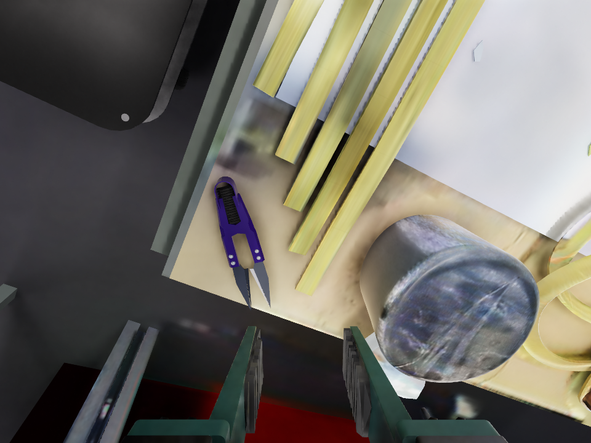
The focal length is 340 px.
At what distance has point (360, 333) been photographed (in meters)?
0.165

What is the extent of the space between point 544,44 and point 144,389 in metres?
1.396

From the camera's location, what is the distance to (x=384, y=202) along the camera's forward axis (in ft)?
0.816

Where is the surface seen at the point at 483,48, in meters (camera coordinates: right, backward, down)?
(0.114, -0.210, -0.105)

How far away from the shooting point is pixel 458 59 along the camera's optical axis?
0.211 m

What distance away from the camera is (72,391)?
1.107m

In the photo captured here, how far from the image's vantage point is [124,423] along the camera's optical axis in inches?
33.59

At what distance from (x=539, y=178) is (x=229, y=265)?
9.13 inches

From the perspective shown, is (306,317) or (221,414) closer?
(221,414)

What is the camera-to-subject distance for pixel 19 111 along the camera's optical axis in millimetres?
867

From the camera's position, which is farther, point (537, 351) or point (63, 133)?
point (63, 133)

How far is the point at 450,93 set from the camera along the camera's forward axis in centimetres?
21.9

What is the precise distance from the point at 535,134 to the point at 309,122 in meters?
0.155

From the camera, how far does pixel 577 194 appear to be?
0.841ft

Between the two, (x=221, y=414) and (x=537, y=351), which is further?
(x=537, y=351)

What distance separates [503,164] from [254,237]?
0.181 metres

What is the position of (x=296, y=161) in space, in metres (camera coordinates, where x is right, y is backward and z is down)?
(0.000, -0.221, -0.039)
